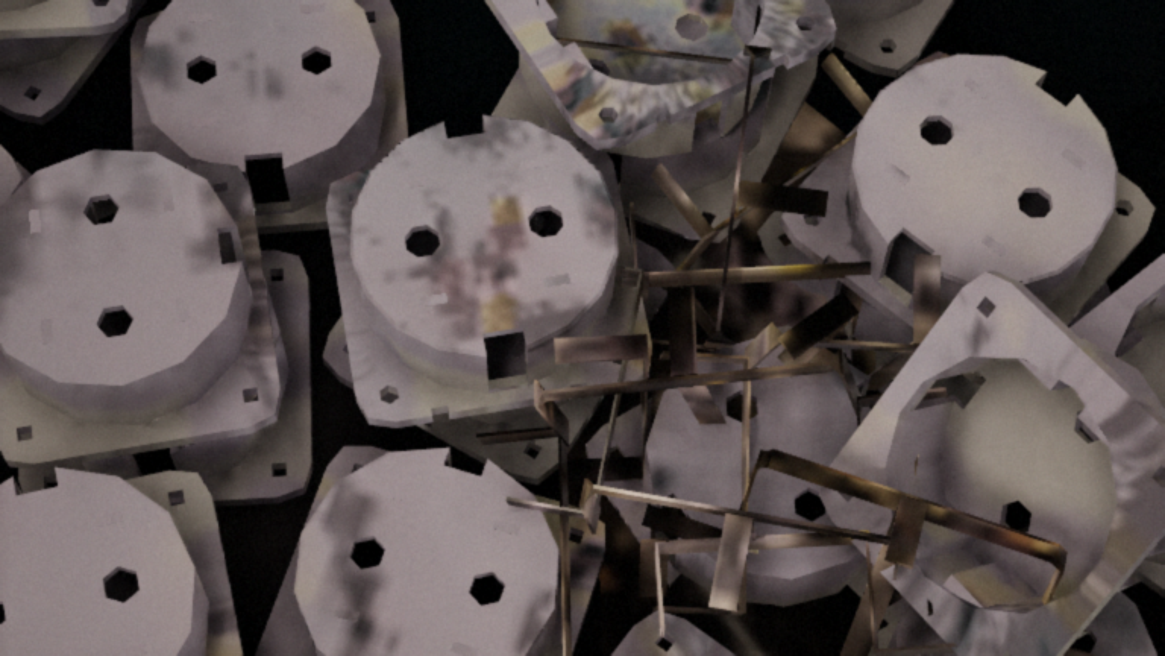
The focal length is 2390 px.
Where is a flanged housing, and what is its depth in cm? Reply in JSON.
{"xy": [70, 374], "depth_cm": 35.6}
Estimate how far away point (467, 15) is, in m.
0.427
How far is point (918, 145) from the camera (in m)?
0.374
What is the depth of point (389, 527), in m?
0.366
